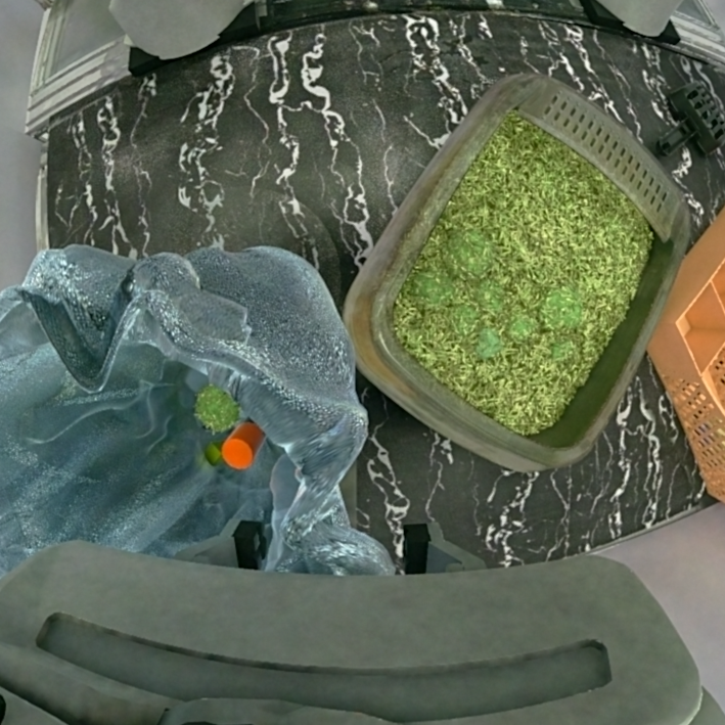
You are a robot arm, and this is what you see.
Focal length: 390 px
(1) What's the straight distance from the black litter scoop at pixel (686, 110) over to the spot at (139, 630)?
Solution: 68.1 cm
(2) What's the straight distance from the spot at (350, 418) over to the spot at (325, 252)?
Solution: 28.6 cm
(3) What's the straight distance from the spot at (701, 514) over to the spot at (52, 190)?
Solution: 105.6 cm
